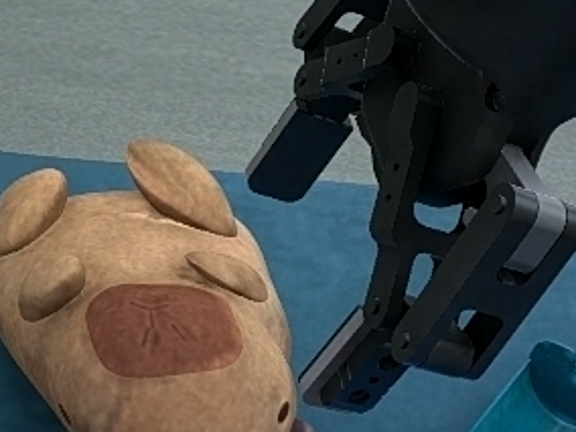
What's the as-the-crow-flies distance from the teal half tube at (530, 422) to the tan plush animal at (175, 301)?
Answer:
23.0 centimeters
In terms of distance to the camera, which is greater: the point at (451, 211) or the teal half tube at (530, 422)?
Answer:
The point at (451, 211)
Checking: how far is the point at (447, 122) from my camera right now?
Answer:
40.0 centimeters
what depth is the tan plush animal at (175, 301) at
Answer:
65.8 centimeters
Please tell me the depth of the point at (321, 242) as seen from the camera.
Answer:
90.9 centimeters
